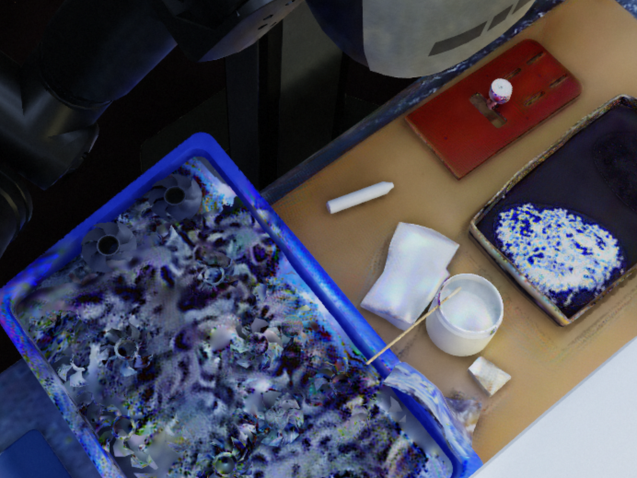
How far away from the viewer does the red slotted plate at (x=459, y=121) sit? Roughly 117.7 centimetres
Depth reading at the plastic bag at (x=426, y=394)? Roughly 94.9 centimetres
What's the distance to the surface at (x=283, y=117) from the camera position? Roughly 131.3 centimetres
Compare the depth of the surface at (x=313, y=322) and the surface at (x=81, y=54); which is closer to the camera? The surface at (x=81, y=54)
